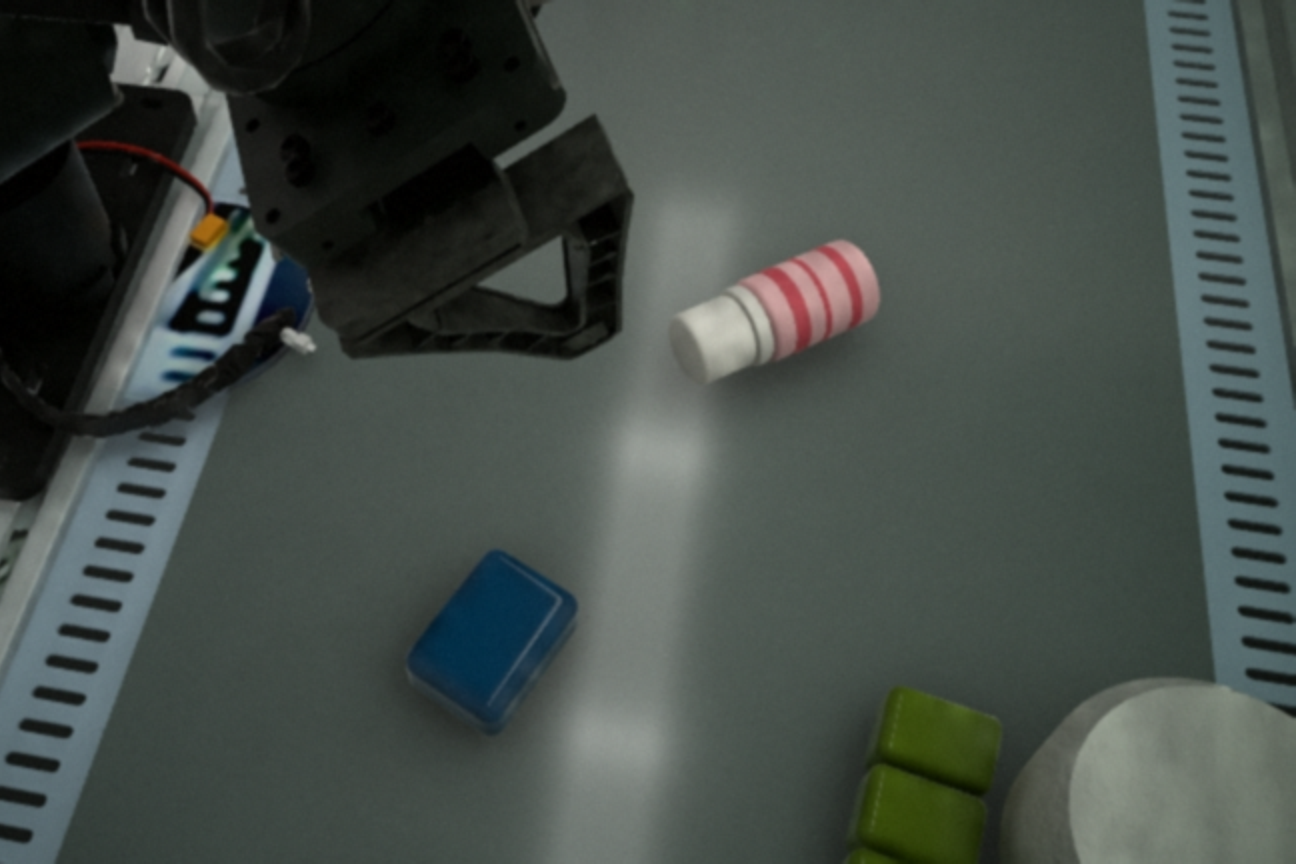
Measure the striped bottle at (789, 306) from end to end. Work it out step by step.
Real size ≈ 7.7 cm
Edges: (674, 357), (873, 270)
Size in pixels = √((873 - 674)² + (357 - 270)²) = 217 px
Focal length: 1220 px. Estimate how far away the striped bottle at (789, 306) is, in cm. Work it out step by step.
Depth = focal length × real size / size in pixels = 1220 × 7.7 / 217 = 43.3 cm
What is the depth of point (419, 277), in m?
0.24
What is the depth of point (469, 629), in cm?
37.7
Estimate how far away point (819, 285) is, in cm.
43.2
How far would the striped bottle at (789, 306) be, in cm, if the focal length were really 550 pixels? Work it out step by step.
Depth = focal length × real size / size in pixels = 550 × 7.7 / 217 = 19.5 cm
